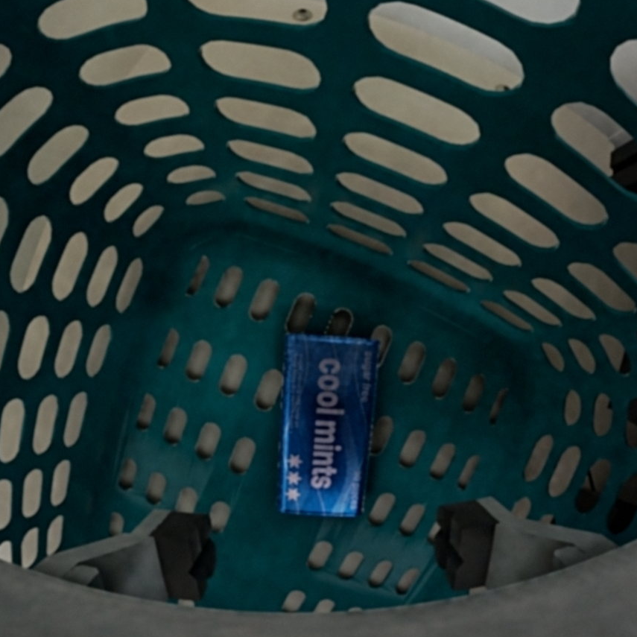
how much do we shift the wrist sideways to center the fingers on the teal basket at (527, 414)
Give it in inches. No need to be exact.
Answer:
Right by 4 in.
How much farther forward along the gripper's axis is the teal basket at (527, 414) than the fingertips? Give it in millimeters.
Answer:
70 mm.
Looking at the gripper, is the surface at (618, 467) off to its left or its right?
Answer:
Right.
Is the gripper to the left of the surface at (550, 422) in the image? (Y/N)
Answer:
Y.
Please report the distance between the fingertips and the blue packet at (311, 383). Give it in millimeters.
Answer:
69 mm.
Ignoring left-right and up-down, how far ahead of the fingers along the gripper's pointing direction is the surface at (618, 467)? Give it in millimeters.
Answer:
10 mm.
